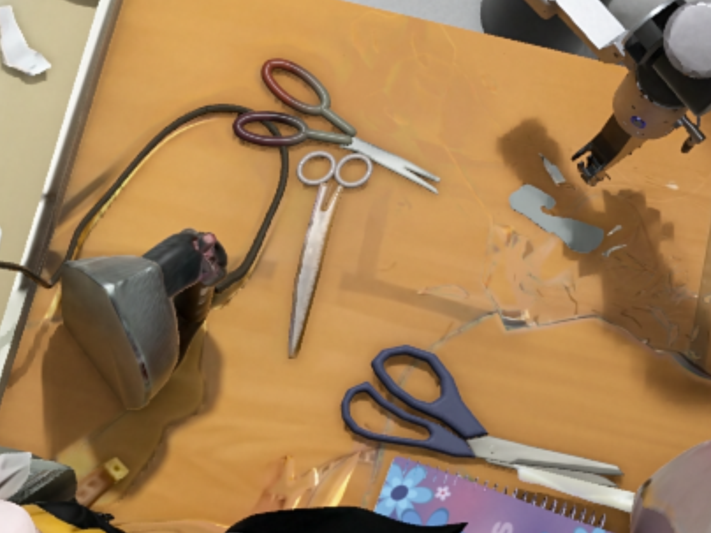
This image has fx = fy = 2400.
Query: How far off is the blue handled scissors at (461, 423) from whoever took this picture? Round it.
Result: 2.1 m.
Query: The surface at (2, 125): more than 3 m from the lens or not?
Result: No.
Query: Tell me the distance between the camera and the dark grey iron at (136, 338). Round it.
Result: 1.9 m.
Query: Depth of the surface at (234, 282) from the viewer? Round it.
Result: 2.1 m.
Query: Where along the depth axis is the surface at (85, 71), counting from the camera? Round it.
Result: 2.1 m.
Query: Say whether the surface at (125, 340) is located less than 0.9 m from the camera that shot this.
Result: No.
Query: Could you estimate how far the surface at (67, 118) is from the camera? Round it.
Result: 2.0 m.
